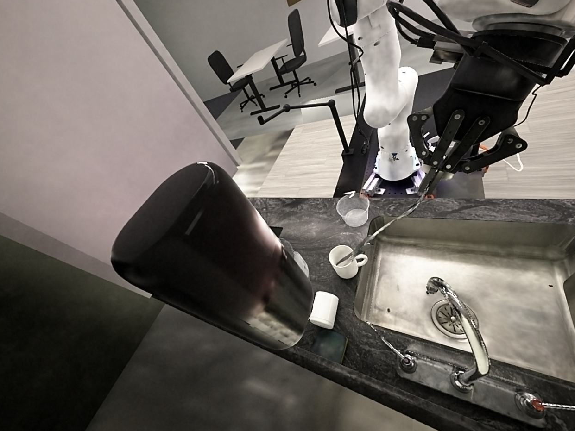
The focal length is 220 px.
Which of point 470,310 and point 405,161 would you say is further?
point 405,161

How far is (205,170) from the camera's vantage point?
0.210 meters

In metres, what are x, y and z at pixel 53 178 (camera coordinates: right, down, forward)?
(-0.287, -0.045, 0.268)

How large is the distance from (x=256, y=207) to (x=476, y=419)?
39.54 inches

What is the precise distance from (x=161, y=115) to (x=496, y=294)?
0.983 metres

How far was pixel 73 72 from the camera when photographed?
0.920ft

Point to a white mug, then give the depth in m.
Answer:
(325,320), 0.614 m

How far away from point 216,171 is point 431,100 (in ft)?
5.177

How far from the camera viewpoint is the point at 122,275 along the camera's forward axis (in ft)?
0.556

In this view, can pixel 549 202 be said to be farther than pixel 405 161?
No

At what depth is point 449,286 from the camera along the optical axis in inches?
14.06

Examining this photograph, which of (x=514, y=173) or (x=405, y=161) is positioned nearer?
(x=405, y=161)

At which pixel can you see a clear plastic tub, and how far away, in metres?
(350, 209), 0.897 metres

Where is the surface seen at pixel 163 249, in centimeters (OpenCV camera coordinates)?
(-9.2, 2.5, 16.2)

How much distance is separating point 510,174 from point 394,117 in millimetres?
1550

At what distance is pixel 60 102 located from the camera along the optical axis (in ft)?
0.890

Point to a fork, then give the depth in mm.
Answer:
(408, 212), 352 mm

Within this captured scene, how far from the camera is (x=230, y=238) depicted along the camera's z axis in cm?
20.7

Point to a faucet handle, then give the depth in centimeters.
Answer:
[533,402], 39.1 centimeters

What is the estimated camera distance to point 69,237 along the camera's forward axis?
11.12 inches

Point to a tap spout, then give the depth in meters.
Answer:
(480, 358), 0.307 meters

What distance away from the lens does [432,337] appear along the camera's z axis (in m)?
0.662
